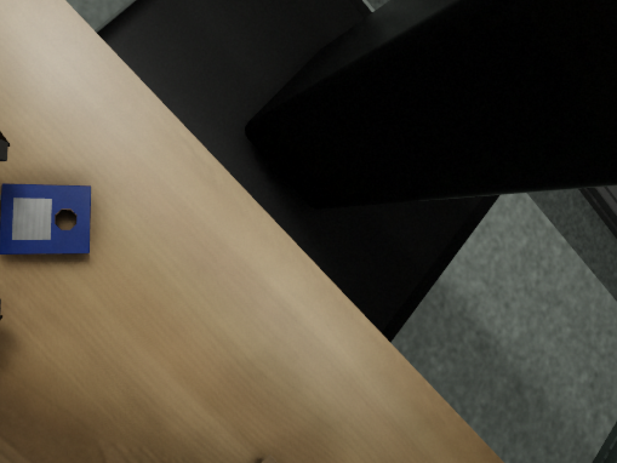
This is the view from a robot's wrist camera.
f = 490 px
The spot at (199, 377) is at a depth of eight inches.
Measured in 3D, the distance from the blue transistor @ (26, 236) to the spot at (46, 11) is four inches.
In camera coordinates, the blue transistor @ (26, 236) has a depth of six inches.
The extra depth of the spot at (309, 390) over the spot at (46, 11) is two inches.
The camera sees the spot at (228, 70) at a depth of twenty-four inches.
Between the spot at (198, 257) and the spot at (58, 120), the more distant from the lens is the spot at (198, 257).
Judging by eye, the spot at (70, 29) is seven inches from the camera.
